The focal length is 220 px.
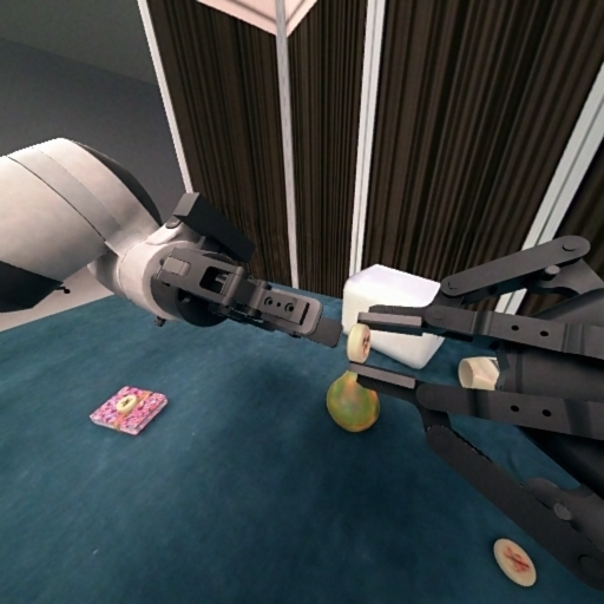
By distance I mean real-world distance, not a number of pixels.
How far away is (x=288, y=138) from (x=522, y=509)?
1349 millimetres

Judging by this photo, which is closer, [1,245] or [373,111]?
[1,245]

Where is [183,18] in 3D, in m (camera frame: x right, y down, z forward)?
(-0.392, -0.939, 0.720)

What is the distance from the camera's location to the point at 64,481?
260 millimetres

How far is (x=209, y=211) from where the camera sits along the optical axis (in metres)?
0.213

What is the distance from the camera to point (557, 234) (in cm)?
53.8

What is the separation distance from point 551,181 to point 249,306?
2.613ft

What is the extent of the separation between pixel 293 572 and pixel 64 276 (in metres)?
0.343

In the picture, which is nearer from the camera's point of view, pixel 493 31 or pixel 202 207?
pixel 202 207

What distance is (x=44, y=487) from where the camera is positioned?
255mm

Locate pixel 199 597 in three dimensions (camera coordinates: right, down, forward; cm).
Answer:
(-8.6, 24.8, 18.3)

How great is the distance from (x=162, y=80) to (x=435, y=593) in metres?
1.300

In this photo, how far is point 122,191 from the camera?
0.214 meters

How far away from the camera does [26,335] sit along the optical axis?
1.775 feet

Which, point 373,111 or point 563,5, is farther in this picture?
point 373,111

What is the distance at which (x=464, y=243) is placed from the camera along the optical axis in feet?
2.208

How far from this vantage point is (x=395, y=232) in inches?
31.16
